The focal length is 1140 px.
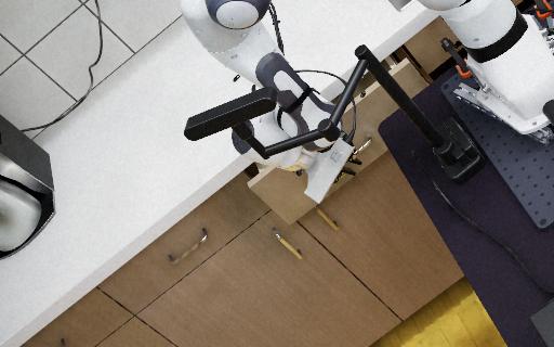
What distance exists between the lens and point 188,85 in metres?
2.74

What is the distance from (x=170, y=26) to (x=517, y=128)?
122.0 centimetres

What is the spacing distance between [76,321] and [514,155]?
3.761ft

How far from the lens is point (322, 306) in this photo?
2851 millimetres

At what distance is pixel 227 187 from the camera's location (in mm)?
2549

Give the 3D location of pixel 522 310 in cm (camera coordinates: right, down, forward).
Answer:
(39.5, 22.1, 184.7)

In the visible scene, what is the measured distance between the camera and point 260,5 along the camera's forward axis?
1.83 m

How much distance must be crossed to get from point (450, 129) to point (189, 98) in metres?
0.81

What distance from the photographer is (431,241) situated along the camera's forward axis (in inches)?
111.23

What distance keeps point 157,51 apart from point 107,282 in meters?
0.64

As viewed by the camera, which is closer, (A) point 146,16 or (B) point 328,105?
(B) point 328,105

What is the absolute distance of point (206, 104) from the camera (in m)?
2.65

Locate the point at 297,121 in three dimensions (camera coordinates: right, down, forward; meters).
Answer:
(0.037, -0.094, 2.098)

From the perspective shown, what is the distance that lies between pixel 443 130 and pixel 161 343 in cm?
100.4

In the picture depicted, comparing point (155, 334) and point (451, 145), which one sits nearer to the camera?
point (451, 145)

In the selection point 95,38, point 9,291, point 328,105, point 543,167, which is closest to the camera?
point 543,167

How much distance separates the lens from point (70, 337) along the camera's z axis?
8.785 ft

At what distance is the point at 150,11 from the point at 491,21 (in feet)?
3.96

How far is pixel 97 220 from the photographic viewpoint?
8.671 feet

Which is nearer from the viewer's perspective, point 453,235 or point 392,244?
point 453,235

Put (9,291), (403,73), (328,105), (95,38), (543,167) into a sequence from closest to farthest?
(543,167)
(328,105)
(403,73)
(9,291)
(95,38)

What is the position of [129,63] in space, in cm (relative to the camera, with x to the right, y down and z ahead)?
(-38.3, -28.5, 296.9)

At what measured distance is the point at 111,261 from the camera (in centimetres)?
253.9
